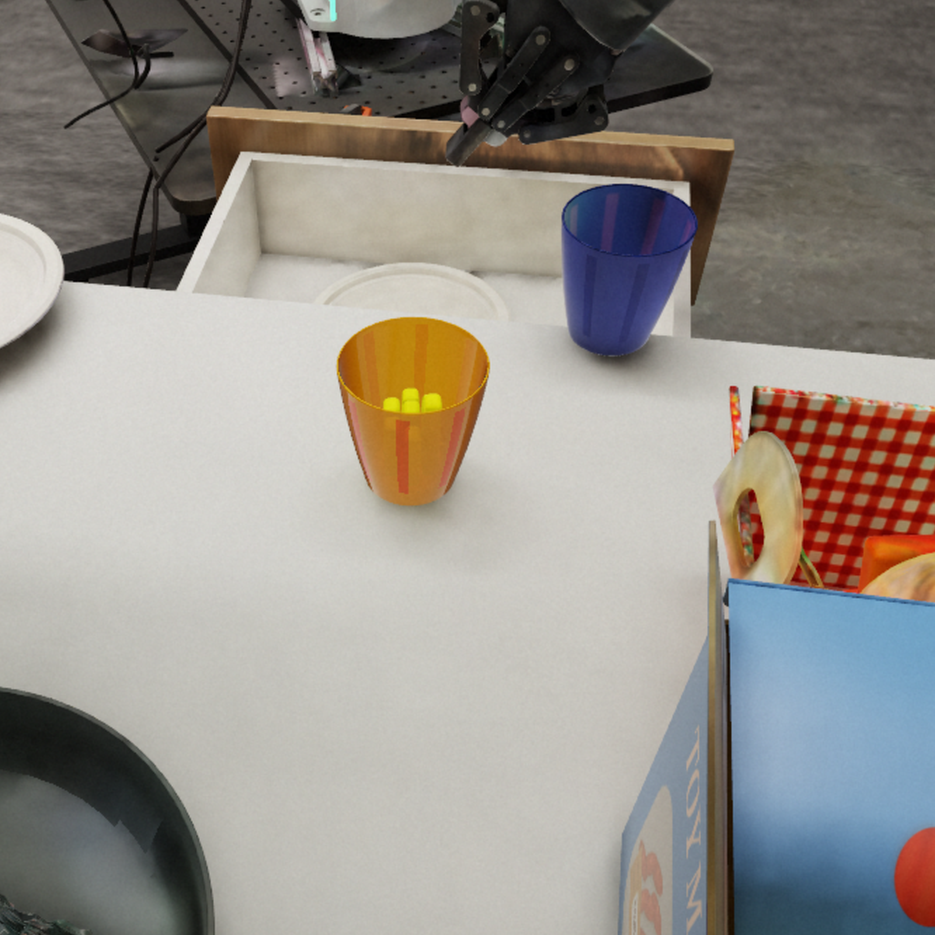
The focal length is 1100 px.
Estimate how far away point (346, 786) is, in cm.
50.7
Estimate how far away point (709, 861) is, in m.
0.253
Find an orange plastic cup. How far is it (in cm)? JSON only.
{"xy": [385, 455], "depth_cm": 57.6}
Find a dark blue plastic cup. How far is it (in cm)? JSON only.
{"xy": [632, 274], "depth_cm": 62.9}
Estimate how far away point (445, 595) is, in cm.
57.5
